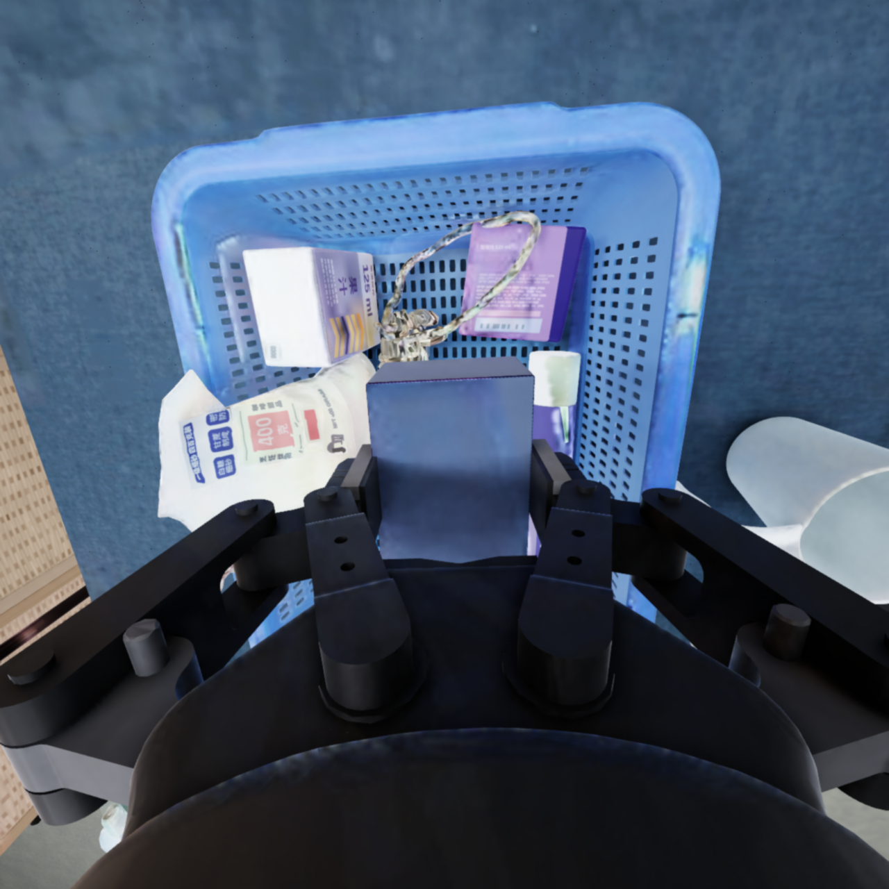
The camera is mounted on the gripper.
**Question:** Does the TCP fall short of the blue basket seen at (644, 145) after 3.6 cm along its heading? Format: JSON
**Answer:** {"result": true}

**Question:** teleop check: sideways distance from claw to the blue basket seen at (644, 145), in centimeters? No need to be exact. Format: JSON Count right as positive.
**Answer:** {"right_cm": 8}

